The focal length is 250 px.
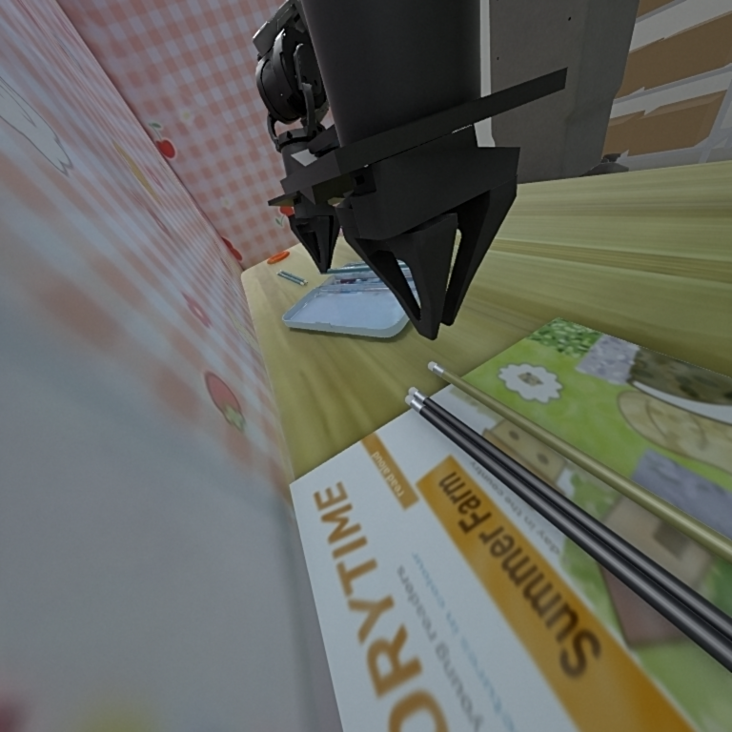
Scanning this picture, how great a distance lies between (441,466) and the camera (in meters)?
0.15

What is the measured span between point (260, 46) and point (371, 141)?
1.219 feet

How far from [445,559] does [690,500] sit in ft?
0.34

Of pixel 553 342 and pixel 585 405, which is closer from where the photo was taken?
pixel 585 405

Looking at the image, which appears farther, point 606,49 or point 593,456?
point 606,49

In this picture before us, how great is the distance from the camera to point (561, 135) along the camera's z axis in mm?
508

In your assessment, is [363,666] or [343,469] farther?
[343,469]

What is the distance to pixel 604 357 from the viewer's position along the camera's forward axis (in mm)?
165

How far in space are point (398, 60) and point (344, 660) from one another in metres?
0.22

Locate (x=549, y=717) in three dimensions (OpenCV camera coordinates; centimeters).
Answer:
(5.9, 11.2, 8.1)

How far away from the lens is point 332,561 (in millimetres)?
132

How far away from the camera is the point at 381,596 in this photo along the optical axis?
0.380ft

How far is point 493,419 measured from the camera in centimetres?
16.0

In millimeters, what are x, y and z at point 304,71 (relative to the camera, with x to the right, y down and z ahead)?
(-69, -331, 284)

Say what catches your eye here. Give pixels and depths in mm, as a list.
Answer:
- yellow pencil (702, 537): 93 mm
- black pencil (541, 486): 120 mm
- pale blue pencil case (367, 315): 319 mm

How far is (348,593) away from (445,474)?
0.247ft

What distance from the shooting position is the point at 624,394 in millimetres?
145

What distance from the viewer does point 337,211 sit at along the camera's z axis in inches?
5.23
